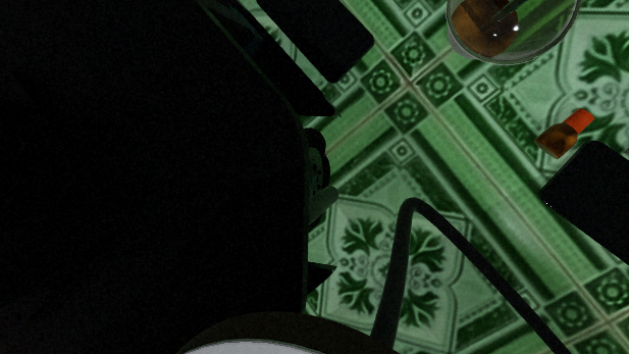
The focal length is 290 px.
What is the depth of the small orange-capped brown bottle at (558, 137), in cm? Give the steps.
Actual span ≈ 4.3 cm
Edges: (545, 151), (570, 126)
Span in the image = sqrt((570 - 545)^2 + (151 - 126)^2) = 35 px
Depth = focal length * actual span / span in the image = 290 * 4.3 / 35 = 35.6 cm
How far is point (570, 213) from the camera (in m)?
0.391
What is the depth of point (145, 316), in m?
0.255
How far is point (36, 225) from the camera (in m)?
0.215
